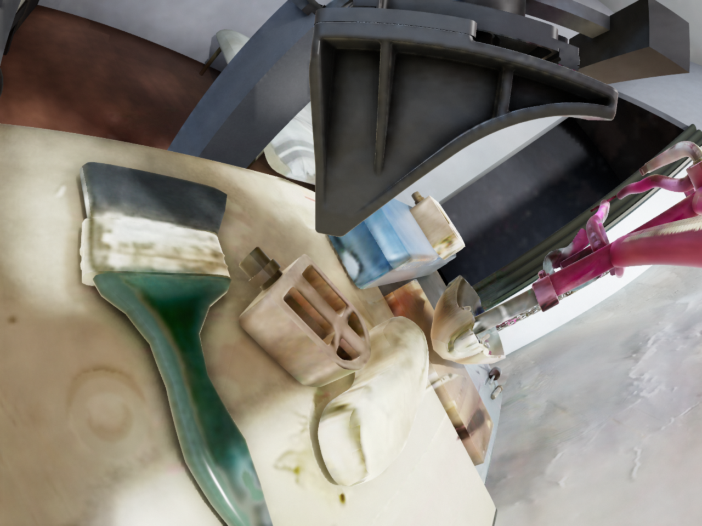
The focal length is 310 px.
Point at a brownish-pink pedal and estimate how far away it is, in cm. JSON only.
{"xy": [282, 309], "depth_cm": 16.1}
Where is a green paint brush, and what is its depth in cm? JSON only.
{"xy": [177, 264], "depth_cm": 14.2}
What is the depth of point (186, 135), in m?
0.603
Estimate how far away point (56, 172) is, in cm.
11.3
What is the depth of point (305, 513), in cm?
12.7
